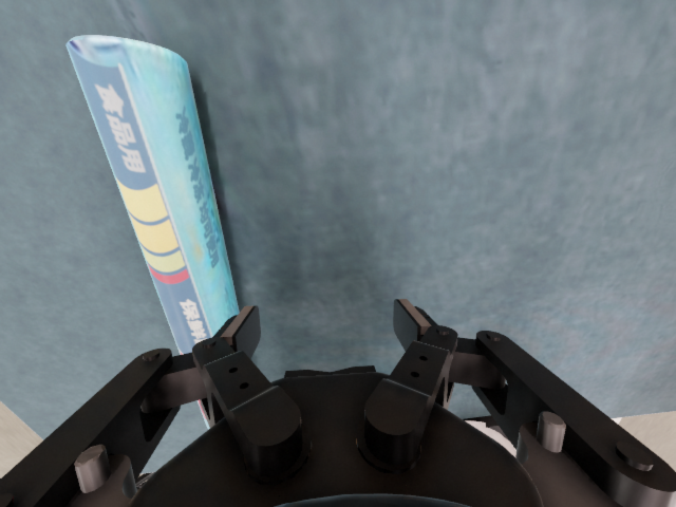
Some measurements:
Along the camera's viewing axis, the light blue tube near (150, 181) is 12.9 cm out.
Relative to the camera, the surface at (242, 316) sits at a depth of 12.5 cm.
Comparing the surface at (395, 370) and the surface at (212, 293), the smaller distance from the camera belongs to the surface at (395, 370).
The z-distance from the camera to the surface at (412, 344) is 8.5 cm.
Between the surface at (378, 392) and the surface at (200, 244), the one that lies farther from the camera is the surface at (200, 244).
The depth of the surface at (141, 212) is 13.6 cm.
